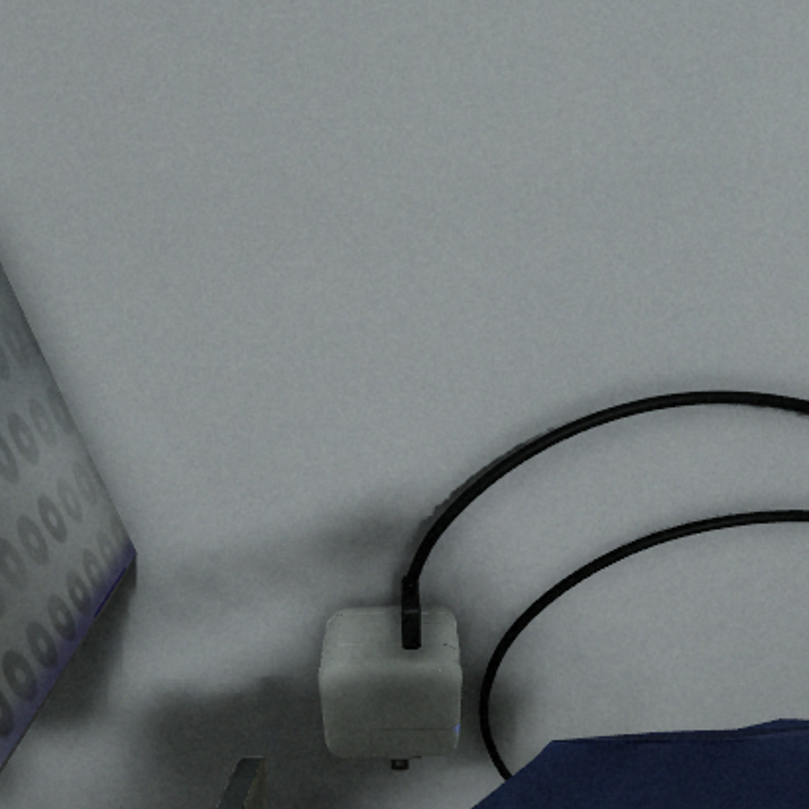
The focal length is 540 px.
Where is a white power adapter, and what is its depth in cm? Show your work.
Position in the image: (400, 701)
Endpoints: (390, 606), (390, 759)
Size in the image = 759 - 606 = 153 px
True size: about 5.0 cm
Distance from the camera = focal length * true size / size in the image = 540 * 5.0 / 153 = 17.6 cm
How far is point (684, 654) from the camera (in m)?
0.201
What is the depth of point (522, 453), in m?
0.150
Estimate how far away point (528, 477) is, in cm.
16.5
